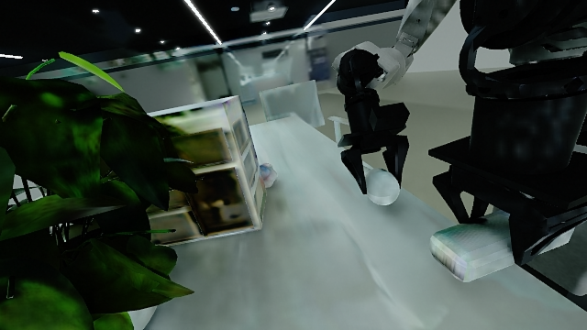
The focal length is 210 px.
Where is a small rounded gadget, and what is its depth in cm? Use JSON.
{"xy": [389, 192], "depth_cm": 32.7}
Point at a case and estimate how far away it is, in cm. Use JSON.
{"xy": [490, 242], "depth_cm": 19.1}
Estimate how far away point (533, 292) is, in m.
0.228
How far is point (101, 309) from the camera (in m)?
0.158
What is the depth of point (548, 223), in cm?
13.9
